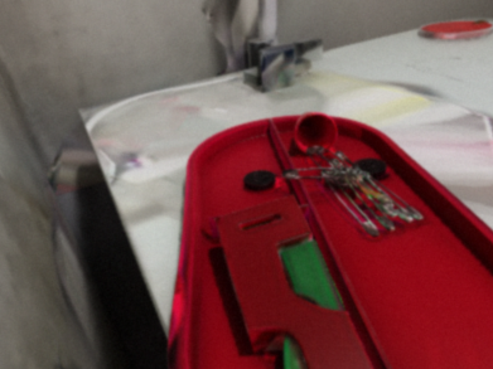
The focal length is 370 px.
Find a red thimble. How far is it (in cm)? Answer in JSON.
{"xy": [325, 130], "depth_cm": 14.7}
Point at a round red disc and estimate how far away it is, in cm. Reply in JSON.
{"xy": [472, 29], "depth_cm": 27.6}
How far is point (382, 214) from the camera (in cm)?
10.5
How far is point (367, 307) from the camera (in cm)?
7.9
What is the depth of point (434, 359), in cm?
6.7
